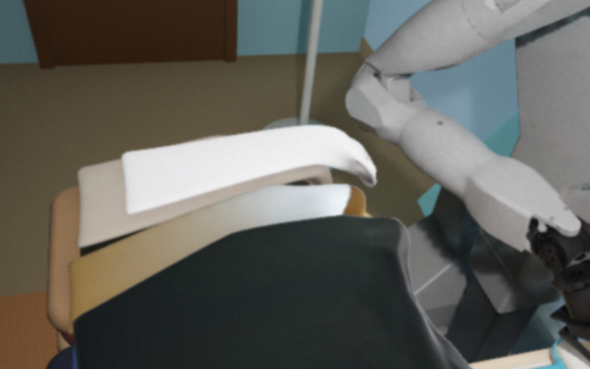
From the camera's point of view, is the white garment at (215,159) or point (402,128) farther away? Point (402,128)
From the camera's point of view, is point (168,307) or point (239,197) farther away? Point (239,197)
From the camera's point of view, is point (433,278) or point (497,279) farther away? Point (433,278)
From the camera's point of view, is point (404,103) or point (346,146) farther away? Point (404,103)
